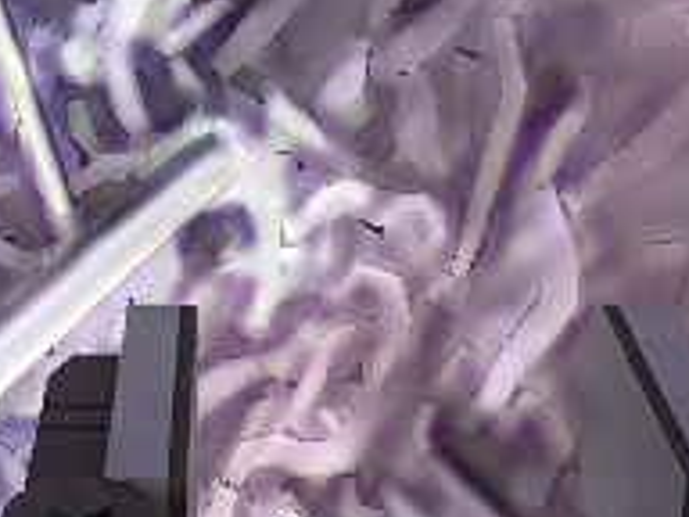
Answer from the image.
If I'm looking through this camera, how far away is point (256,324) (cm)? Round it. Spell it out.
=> thirty-two centimetres
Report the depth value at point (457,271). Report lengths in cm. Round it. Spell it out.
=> thirty centimetres
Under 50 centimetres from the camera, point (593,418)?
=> yes
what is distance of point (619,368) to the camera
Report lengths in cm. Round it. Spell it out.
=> eighteen centimetres
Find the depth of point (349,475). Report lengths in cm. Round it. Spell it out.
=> thirty-two centimetres
